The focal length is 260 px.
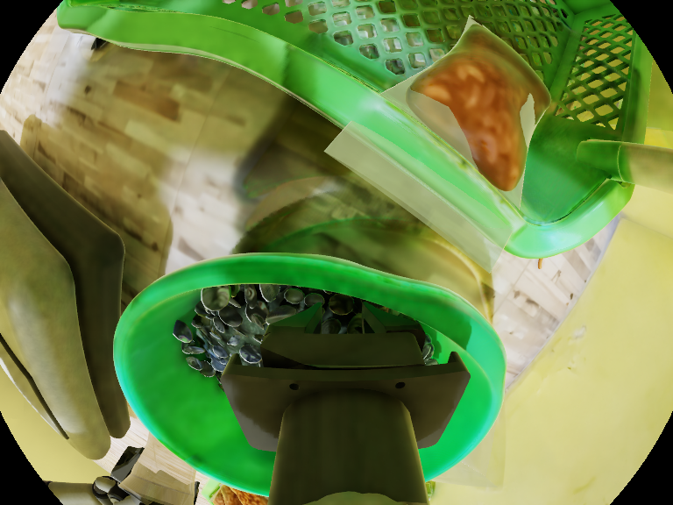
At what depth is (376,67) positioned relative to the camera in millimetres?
158

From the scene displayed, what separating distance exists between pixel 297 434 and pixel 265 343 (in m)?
0.043

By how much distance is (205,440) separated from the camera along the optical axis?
0.222 meters

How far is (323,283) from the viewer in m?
0.109

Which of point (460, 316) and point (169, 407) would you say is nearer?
point (460, 316)

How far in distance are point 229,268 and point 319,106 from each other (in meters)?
0.092

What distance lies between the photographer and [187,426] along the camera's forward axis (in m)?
0.212

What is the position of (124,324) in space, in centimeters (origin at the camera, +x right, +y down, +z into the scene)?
(-13.8, 4.7, 12.3)

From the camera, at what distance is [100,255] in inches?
6.69

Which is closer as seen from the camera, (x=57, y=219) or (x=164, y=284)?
(x=164, y=284)

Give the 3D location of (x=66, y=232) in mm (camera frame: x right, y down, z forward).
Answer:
(-266, -19, 150)

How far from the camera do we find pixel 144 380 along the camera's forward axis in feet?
0.563

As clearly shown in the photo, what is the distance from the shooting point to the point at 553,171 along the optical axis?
0.139 m

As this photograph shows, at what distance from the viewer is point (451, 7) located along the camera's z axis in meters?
0.134

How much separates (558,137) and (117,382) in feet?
1.992

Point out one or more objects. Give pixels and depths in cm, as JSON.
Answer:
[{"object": "dark disc", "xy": [343, 301], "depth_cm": 20.3}, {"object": "green plastic rack", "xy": [566, 201], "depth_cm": 12.4}]

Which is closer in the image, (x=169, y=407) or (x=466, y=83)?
(x=466, y=83)

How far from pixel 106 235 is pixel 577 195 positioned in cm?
40.1
